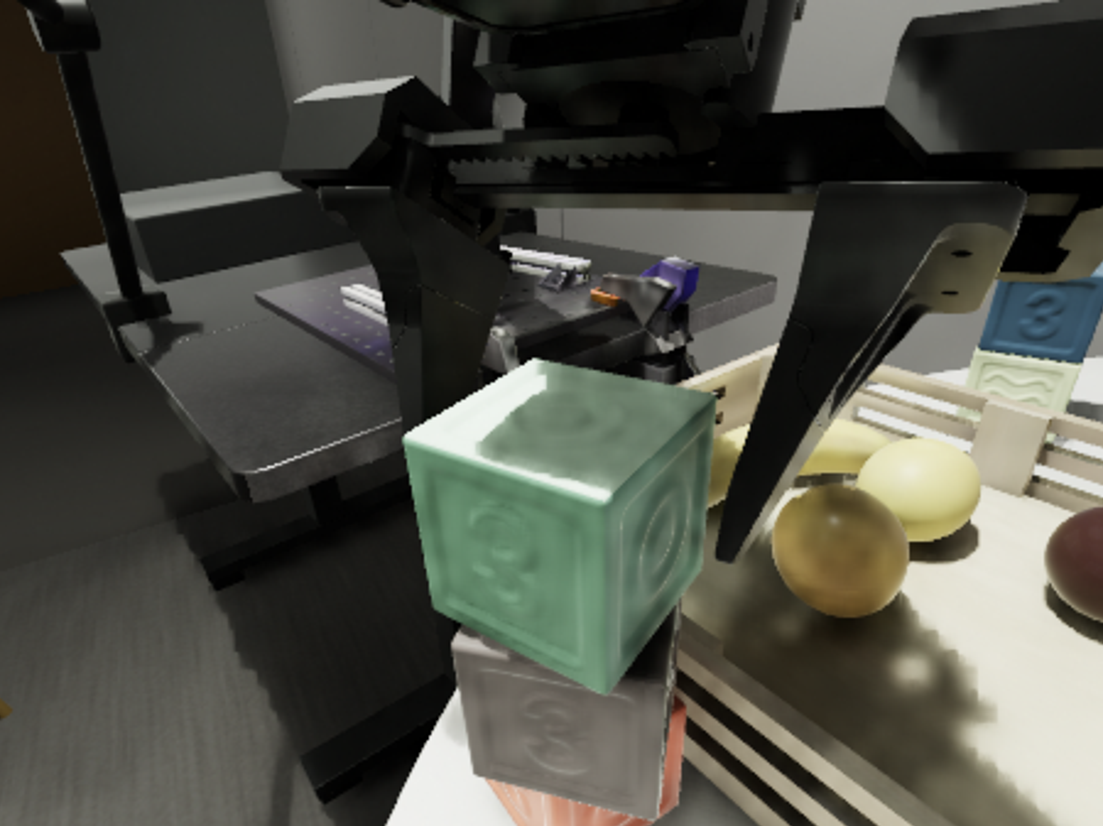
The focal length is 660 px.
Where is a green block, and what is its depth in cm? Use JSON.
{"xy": [552, 538], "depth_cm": 13.4}
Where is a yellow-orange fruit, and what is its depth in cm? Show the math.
Location: (832, 530)
Edge pixels: (795, 595), (885, 505)
Apparent size = √((885 - 795)² + (595 - 505)²) = 127 px
Real size ≈ 5.4 cm
Distance = focal length · real size / apparent size = 660 · 5.4 / 127 = 28.1 cm
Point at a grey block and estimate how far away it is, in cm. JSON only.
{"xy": [513, 694], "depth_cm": 16.9}
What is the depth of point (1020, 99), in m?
0.096
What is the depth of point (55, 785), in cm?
109.5
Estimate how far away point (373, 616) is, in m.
1.380
